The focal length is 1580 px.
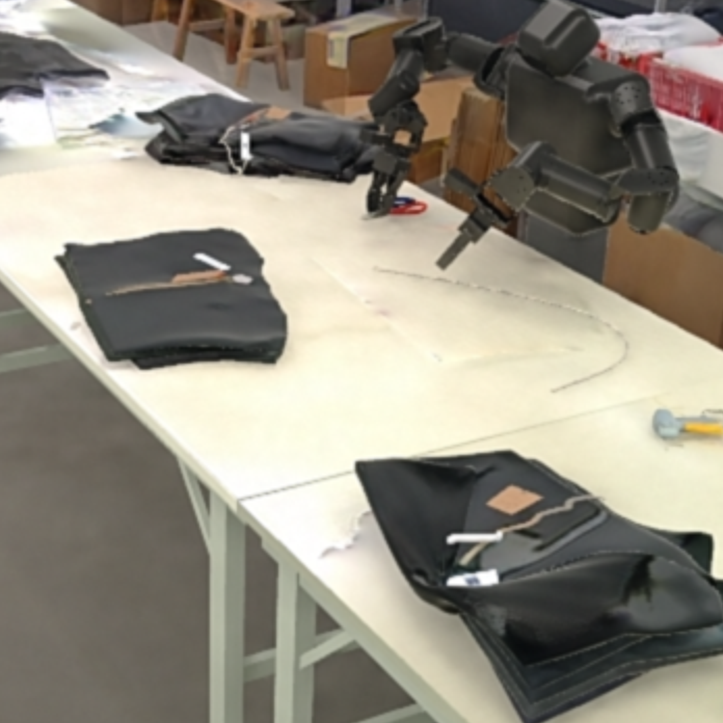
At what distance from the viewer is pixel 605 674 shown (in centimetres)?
221.2

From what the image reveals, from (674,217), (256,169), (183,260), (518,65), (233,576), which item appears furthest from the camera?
(674,217)

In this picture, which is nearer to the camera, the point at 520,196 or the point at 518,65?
the point at 520,196

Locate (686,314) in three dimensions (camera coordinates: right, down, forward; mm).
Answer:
(1054, -150, 5242)

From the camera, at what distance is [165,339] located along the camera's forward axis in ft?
10.37

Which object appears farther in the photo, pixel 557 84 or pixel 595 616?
pixel 557 84

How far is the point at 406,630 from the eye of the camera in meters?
2.36

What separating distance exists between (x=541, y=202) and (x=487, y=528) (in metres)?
1.54

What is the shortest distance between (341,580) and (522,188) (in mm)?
1205

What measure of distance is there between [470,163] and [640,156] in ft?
7.80

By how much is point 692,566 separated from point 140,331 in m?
1.33

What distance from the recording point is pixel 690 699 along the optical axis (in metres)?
2.25

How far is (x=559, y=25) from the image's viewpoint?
3.61 metres

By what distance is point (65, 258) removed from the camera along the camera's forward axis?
142.16 inches

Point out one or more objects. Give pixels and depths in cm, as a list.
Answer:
- folded black garment (300, 140): 426.1 cm
- folded dark garment (140, 289): 336.4 cm

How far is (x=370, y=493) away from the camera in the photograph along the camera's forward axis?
2.54m

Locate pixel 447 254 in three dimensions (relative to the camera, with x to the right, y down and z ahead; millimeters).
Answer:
(191, -237, 3553)

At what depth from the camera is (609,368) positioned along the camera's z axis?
323.1 cm
